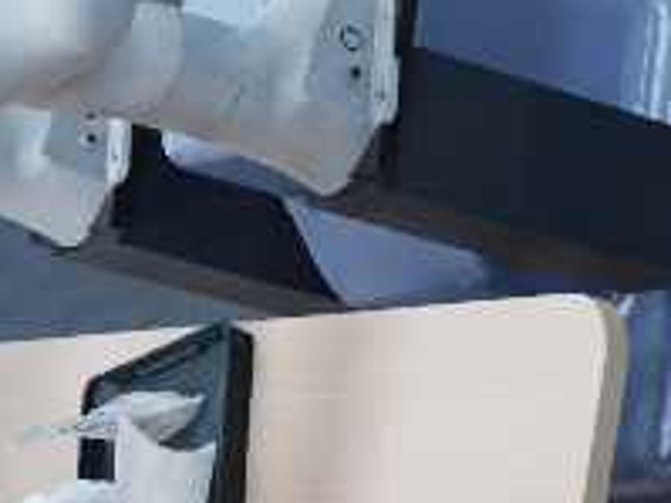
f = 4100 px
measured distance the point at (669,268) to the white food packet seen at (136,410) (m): 0.52
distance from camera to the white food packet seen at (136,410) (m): 3.89
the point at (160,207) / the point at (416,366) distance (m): 0.65
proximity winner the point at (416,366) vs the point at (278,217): point at (416,366)
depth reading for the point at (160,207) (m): 4.20
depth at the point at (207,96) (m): 3.68
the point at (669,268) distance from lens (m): 3.91
